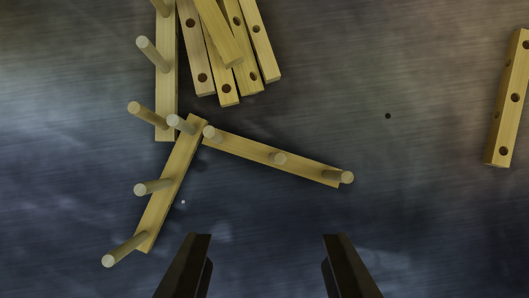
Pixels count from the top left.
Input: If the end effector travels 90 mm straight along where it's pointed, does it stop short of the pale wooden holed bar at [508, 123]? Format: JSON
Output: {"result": true}
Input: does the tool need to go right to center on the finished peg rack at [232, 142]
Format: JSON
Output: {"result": false}
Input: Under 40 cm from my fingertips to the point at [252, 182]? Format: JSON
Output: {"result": true}
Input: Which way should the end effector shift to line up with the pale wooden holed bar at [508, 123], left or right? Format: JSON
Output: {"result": "right"}
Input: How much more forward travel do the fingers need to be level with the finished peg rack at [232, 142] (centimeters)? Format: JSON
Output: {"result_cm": 16.5}
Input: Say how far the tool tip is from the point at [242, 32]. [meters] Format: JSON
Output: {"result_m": 0.223}
